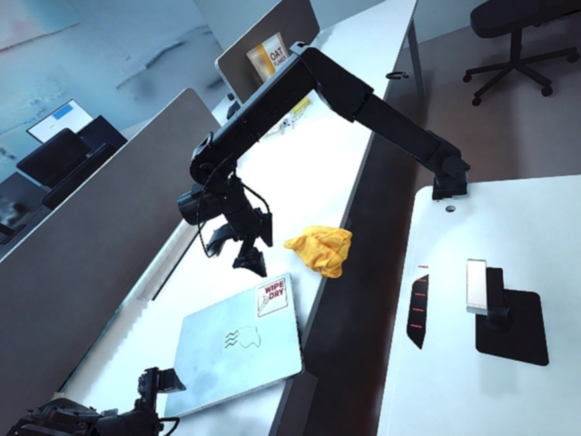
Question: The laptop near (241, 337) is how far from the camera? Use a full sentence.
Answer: Measured from the camera, the laptop near (241, 337) is 59.9 cm away.

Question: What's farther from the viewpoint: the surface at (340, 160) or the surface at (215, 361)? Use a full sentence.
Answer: Comparing how far the surface at (340, 160) and the surface at (215, 361) are from the camera, the farther is the surface at (340, 160).

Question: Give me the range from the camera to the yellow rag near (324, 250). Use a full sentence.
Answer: The estimated depth of the yellow rag near (324, 250) from the camera is 62.5 cm.

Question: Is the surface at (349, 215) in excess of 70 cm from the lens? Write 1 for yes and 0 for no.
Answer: 1

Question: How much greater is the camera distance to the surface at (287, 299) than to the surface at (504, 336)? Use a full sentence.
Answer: Measured from the camera, the surface at (287, 299) sits behind the surface at (504, 336) by 21.1 cm.

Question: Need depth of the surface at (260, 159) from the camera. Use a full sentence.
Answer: From the viewpoint of this photo, the surface at (260, 159) is 117.9 cm away.

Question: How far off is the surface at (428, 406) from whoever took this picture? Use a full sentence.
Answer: From the lens, the surface at (428, 406) is about 39.1 cm away.

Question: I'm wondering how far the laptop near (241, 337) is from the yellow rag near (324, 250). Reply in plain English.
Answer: Straight-line distance, the yellow rag near (324, 250) to the laptop near (241, 337): 26.7 cm.

